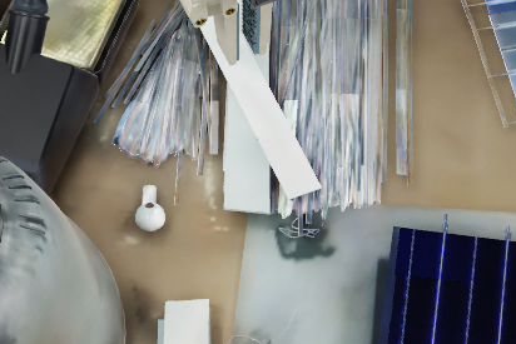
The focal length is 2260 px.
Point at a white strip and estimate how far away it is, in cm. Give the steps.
Pixel: (246, 86)
Endpoints: (244, 113), (274, 97)
Apparent size = √((274 - 244)² + (113 - 97)²) = 34 px
Real size ≈ 2.1 cm
Distance = focal length × real size / apparent size = 2260 × 2.1 / 34 = 139.6 cm
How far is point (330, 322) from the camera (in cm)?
128.8
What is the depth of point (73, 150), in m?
1.35
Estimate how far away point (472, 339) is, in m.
1.25
